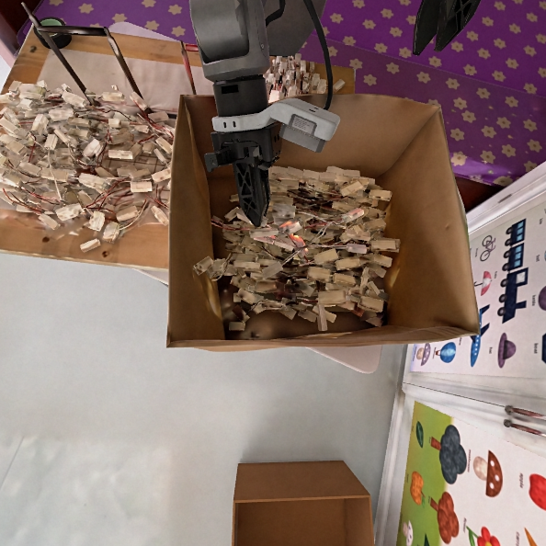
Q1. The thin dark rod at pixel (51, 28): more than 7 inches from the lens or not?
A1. Yes

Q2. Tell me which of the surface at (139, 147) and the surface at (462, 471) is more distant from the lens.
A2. The surface at (462, 471) is deeper.

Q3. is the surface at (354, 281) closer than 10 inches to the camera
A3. No

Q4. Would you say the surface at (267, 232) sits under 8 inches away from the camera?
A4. No

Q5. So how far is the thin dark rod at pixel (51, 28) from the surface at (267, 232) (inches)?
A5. approx 15.0 inches

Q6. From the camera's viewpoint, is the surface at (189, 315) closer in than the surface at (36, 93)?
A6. Yes

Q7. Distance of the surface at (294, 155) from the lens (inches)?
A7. Its depth is about 15.0 inches.

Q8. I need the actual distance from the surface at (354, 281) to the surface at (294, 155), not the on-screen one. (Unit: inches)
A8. Roughly 7.3 inches in a straight line.

